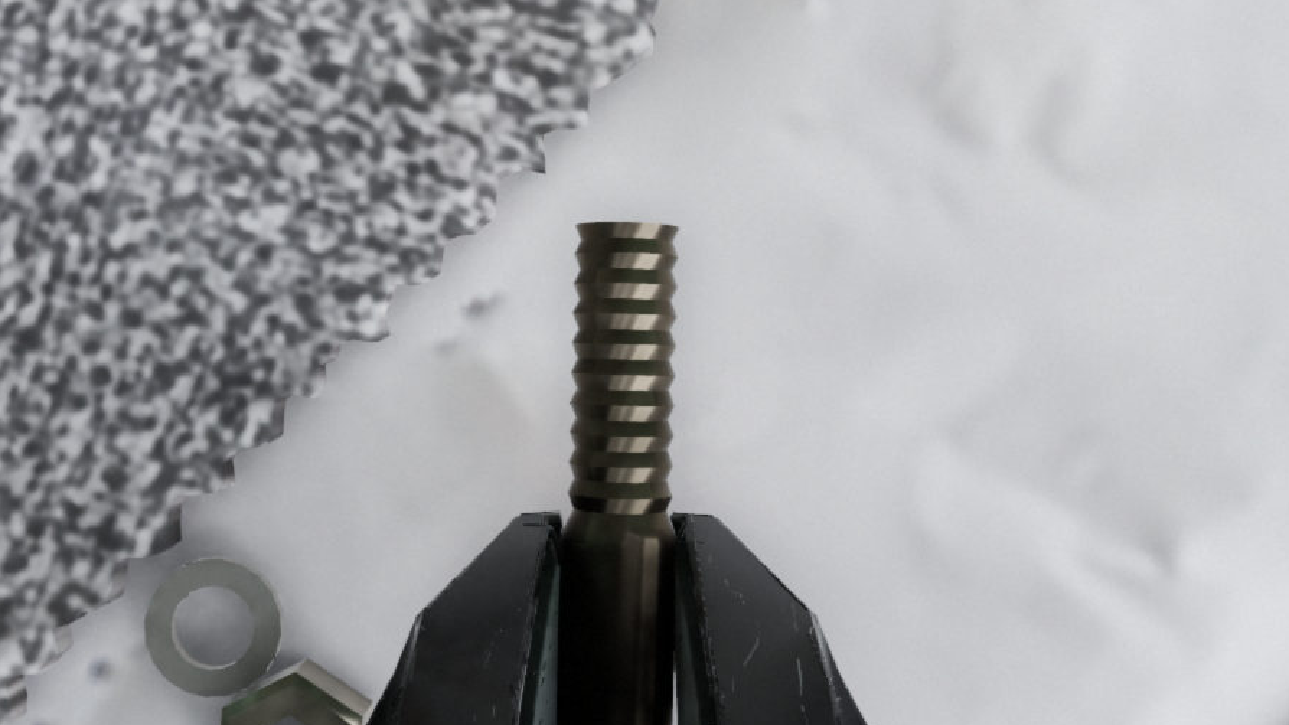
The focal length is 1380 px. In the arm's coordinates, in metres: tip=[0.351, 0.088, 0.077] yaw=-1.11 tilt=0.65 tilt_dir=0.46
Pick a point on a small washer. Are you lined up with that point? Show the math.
Small washer: pixel (178, 660)
Where the gripper would land if it went straight down: (617, 501)
Gap right in the image: about -0.042 m
Gap up in the image: about -0.015 m
Image right, in the arm's axes = (cos(yaw), sin(yaw)) = (cos(-1.11), sin(-1.11)) = (0.445, -0.896)
Image up, in the arm's axes = (-sin(yaw), cos(yaw)) = (0.896, 0.445)
Move = gap right * image right + gap up * image up = -0.042 * (0.445, -0.896) + (-0.015) * (0.896, 0.445) = (-0.032, 0.031) m
Goal = tip + move = (0.351, 0.088) + (-0.032, 0.031) = (0.319, 0.119) m
Length of the move = sqrt((-0.032)^2 + 0.031^2) = 0.045 m
Lined up (within 0.02 m)? 0.045 >= 0.02, so no
